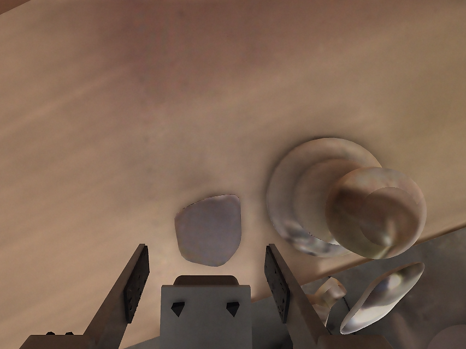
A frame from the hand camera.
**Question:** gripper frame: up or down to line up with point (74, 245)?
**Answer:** down

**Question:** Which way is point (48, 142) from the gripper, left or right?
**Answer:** left

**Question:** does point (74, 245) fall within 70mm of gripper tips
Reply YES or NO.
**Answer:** NO

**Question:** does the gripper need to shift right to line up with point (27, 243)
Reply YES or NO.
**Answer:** NO

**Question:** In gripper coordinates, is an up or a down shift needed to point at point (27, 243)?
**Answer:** down

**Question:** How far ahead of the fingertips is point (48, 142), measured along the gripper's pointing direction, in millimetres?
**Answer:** 83mm

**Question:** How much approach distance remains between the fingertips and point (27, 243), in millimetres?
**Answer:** 61mm

